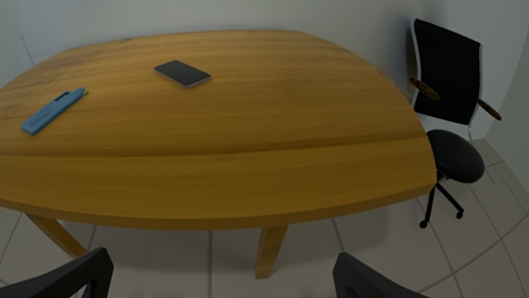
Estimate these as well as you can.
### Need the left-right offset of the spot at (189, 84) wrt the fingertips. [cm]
Left by 9.3 centimetres.

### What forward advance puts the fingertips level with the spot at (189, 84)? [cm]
Around 43.9 centimetres.

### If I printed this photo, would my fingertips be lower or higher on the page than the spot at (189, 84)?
Lower.

